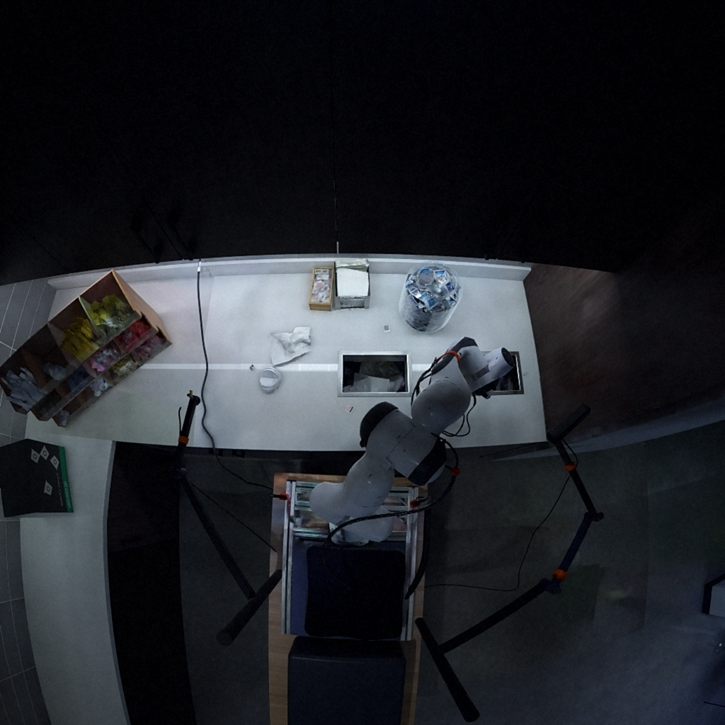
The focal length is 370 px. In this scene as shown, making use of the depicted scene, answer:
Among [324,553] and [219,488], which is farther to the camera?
[219,488]

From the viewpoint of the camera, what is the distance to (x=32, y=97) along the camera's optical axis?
340 millimetres

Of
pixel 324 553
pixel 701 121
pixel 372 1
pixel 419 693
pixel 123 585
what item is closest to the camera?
pixel 372 1

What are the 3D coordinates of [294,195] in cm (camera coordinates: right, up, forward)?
(-13.7, 34.0, 69.9)

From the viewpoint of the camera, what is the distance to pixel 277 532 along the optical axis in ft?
4.357

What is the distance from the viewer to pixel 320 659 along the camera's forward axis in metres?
1.001

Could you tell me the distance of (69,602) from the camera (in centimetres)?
105.5

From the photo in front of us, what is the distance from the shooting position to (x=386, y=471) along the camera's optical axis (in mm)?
792

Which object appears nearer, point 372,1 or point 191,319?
point 372,1

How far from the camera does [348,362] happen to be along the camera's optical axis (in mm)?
1779

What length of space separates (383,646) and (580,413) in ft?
3.572

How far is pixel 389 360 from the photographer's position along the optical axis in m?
1.526

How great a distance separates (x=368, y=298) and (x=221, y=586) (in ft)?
6.206

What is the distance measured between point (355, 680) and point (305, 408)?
104.3 centimetres

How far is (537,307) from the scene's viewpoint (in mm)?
1475

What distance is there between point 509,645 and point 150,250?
274.1 cm

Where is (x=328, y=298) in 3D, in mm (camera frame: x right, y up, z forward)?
(-138, 257, 1477)
